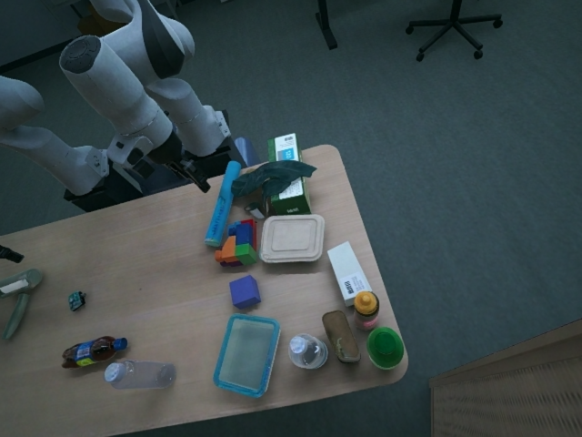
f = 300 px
### how far is it the long blue rolled package near (219, 220) to pixel (220, 211)
In cm, please. Roughly is fine. Answer in a sentence.
A straight line from the long blue rolled package near (219, 220) to pixel (220, 211) would be 3 cm long.

### Would you say the clear bottle near (153, 377) lies more than 90 cm from where the camera is? Answer yes or no.
No.

### the depth at the beige lidded container near (279, 229)? In cm, please. Roughly is fine. Answer in a sentence.
The camera sees the beige lidded container near (279, 229) at a depth of 79 cm.

### Tell me the distance from the camera to the long blue rolled package near (219, 220). In cm, please. Roughly is fine. Answer in a sentence.
The photo places the long blue rolled package near (219, 220) at a depth of 87 cm.

